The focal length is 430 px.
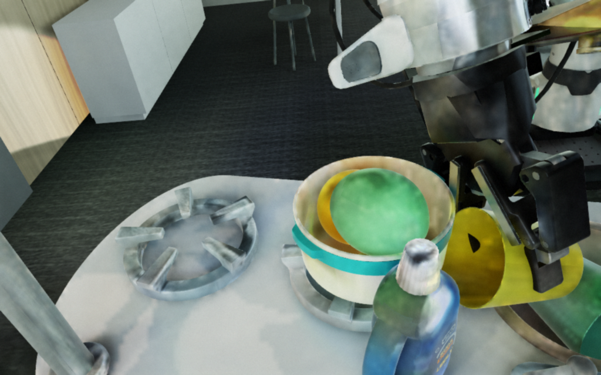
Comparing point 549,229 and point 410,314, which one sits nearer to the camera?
point 410,314

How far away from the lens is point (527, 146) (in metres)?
0.278

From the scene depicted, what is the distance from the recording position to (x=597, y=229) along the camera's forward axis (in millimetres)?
403

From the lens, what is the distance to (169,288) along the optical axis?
1.255ft

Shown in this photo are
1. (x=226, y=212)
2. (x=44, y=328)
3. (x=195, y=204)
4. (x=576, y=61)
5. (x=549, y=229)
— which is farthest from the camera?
(x=576, y=61)

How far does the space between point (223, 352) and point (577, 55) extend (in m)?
0.929

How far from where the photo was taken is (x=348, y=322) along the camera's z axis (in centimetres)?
34.0

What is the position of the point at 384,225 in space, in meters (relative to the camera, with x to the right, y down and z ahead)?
(0.054, 0.025, 0.279)

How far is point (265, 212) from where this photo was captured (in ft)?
1.545

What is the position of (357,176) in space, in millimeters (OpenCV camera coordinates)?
(39, -8, 299)

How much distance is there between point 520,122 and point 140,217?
38.8 cm

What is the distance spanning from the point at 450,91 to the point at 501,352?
0.638 feet

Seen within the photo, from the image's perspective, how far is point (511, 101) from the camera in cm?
27.1

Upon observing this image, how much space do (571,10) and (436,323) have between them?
21.0 centimetres

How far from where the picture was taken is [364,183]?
0.290 m

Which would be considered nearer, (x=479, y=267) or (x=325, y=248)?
(x=325, y=248)

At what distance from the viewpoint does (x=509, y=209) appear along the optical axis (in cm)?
29.1
